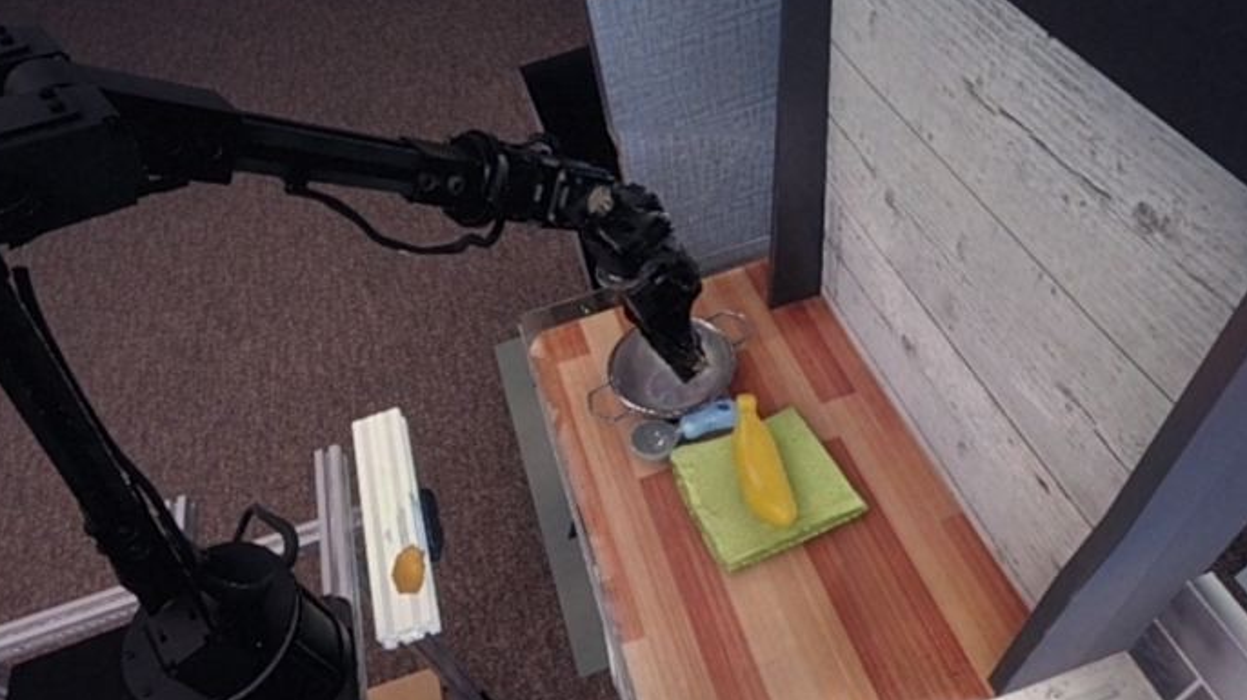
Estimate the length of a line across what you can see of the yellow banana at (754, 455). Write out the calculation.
Real size ≈ 8.9 cm
Endpoints: (736, 404), (779, 526)
Size in pixels = √((779 − 736)² + (526 − 404)²) = 129 px
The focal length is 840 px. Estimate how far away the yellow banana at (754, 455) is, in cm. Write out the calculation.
Depth = focal length × real size / size in pixels = 840 × 8.9 / 129 = 58.0 cm
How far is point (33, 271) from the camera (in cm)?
180.8
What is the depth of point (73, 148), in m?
0.254
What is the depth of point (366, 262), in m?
1.638
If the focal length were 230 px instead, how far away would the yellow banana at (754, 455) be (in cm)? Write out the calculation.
Depth = focal length × real size / size in pixels = 230 × 8.9 / 129 = 15.9 cm
